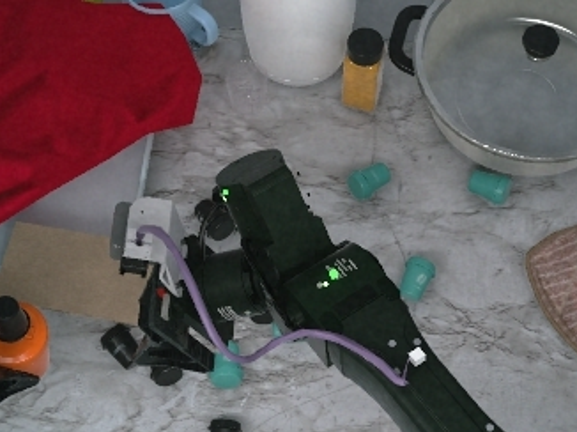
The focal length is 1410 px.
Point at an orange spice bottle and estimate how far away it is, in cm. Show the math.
Pixel: (365, 85)
Edge pixels: (343, 80), (382, 82)
Apparent span = sqrt((382 - 343)**2 + (82 - 80)**2) = 39 px
Real span ~ 4.4 cm
Distance from the camera = focal length * real span / apparent span = 1410 * 4.4 / 39 = 159.1 cm
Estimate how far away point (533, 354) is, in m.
1.511
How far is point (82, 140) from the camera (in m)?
1.517
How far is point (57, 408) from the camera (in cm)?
146.0
